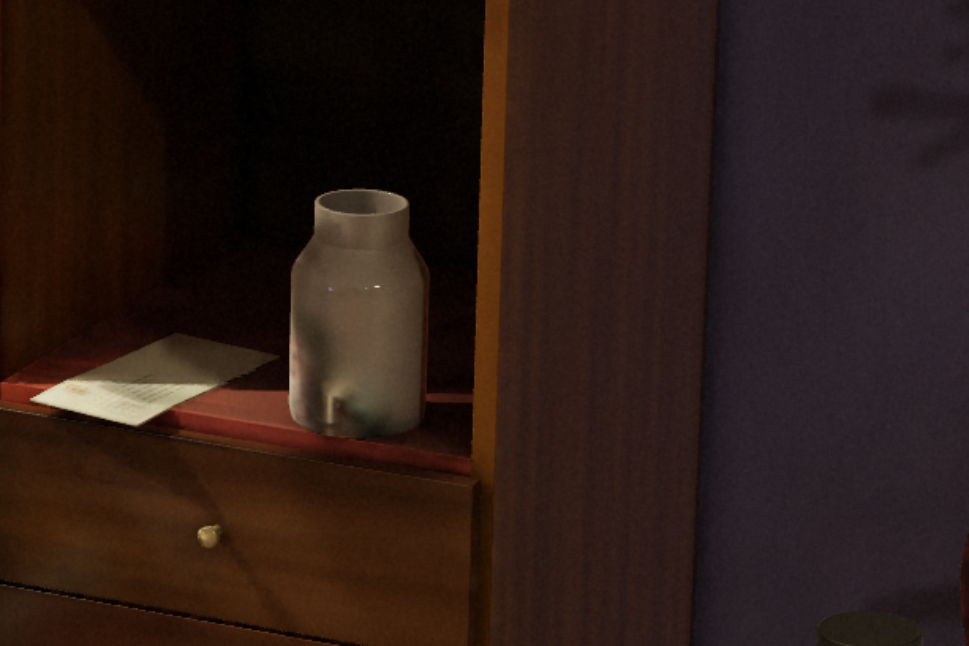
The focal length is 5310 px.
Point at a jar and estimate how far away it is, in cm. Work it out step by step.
Position in the image: (369, 332)
Opposite edges: (356, 437), (362, 189)
Apparent size = √((362 - 356)² + (437 - 189)²) = 248 px
True size ≈ 16.0 cm
Depth = focal length × true size / apparent size = 5310 × 16.0 / 248 = 342.6 cm
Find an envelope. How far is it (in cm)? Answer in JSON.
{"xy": [177, 364], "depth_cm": 350.9}
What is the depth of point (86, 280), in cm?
357.1
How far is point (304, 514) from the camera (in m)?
3.381
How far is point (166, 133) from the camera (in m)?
3.658
